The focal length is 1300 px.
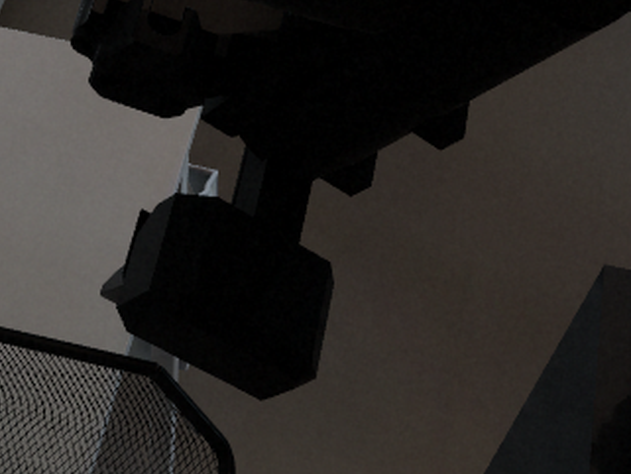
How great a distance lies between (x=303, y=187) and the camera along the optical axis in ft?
1.377

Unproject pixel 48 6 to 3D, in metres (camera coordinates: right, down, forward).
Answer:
(-0.377, -0.325, 1.803)

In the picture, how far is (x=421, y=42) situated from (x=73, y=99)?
0.463 meters

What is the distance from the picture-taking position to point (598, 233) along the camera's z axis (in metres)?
1.696

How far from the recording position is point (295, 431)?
4.926 feet

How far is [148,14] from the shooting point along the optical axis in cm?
34.8

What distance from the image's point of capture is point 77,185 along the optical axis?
744mm

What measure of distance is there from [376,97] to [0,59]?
47.3 centimetres

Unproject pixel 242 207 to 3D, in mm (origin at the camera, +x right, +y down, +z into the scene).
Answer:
(-23, -9, 401)

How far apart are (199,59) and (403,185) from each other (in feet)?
4.428

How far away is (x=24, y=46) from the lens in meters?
0.794

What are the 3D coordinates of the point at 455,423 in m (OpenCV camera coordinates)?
(0.160, 0.217, 1.530)

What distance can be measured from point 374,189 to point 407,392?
0.288 metres

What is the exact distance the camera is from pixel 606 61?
1.853 meters

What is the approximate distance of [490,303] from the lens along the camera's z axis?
5.322 feet

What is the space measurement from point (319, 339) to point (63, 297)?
343 mm

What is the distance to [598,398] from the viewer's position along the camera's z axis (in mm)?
711
